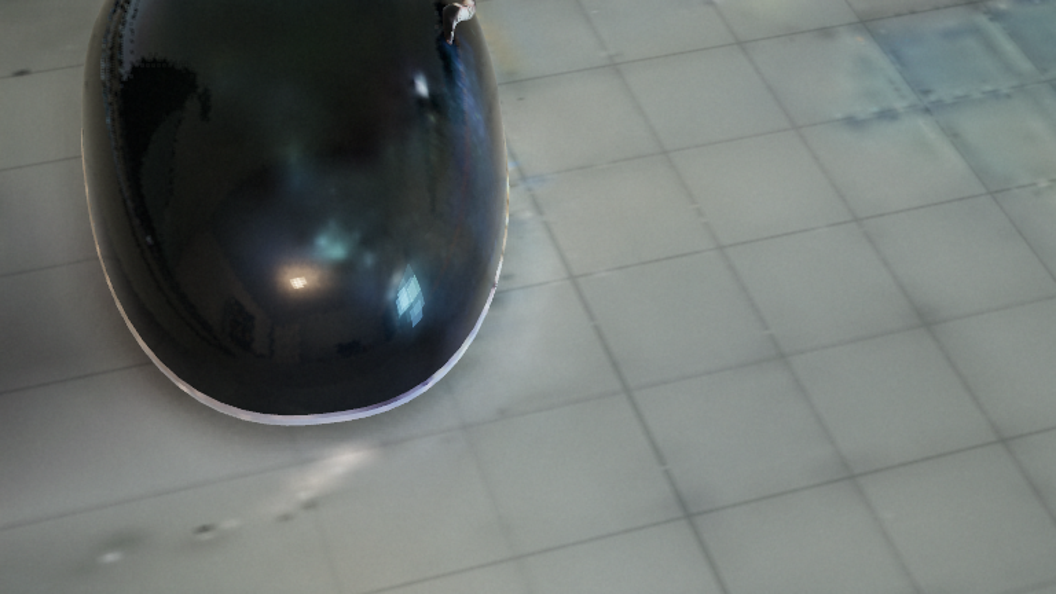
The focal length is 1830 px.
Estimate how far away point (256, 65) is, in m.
0.271
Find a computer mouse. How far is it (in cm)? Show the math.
Pixel: (365, 161)
Opposite edges: (89, 212), (508, 212)
Apparent size = 508 - 89 = 419 px
Actual size ≈ 6.4 cm
Depth = focal length · actual size / apparent size = 1830 · 6.4 / 419 = 28.0 cm
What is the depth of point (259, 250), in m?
0.257
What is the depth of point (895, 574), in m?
0.256
